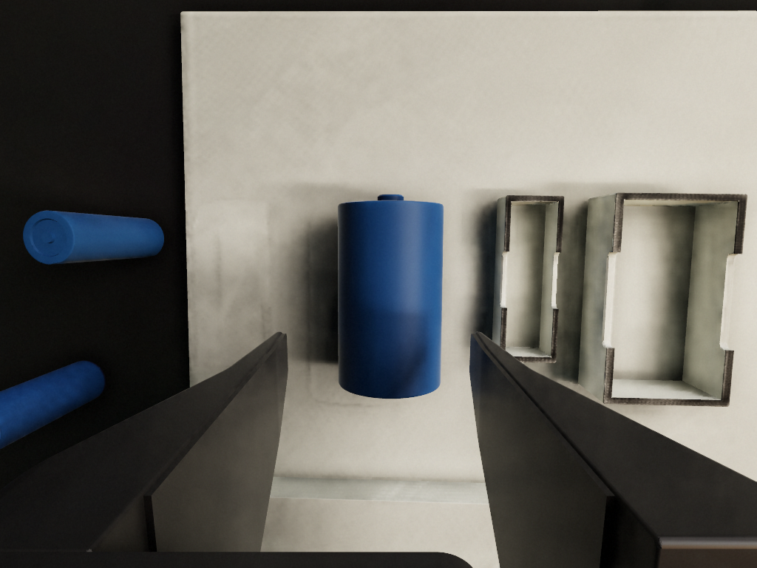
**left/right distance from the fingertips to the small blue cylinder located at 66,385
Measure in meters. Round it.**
Should be 0.11 m to the left.

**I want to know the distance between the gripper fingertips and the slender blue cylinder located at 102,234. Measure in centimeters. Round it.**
Around 9 cm to the slender blue cylinder located at 102,234.

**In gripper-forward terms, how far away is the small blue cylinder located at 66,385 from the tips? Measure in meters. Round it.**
Looks like 0.03 m.

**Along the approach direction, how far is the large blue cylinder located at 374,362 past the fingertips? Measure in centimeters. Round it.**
Approximately 1 cm.

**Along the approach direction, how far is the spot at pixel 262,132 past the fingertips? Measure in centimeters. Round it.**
Close to 5 cm.

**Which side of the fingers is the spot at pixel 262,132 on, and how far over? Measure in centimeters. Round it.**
4 cm to the left, more or less.

